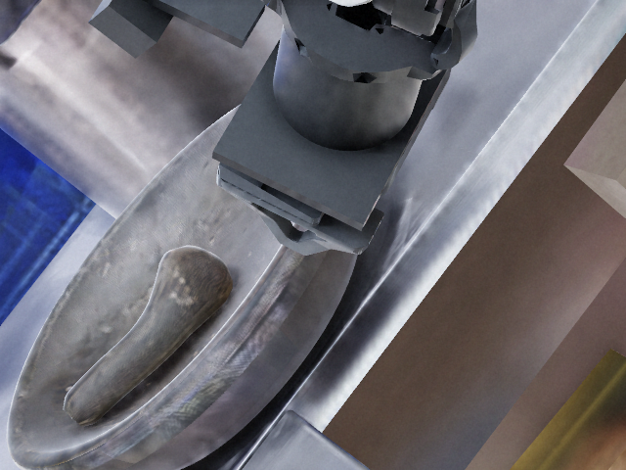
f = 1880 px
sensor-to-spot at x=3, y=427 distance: 1.71 m
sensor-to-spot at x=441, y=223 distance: 1.30 m
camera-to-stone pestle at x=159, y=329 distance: 1.36 m
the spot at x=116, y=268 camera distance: 1.51 m
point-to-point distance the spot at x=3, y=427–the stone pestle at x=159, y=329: 0.40 m
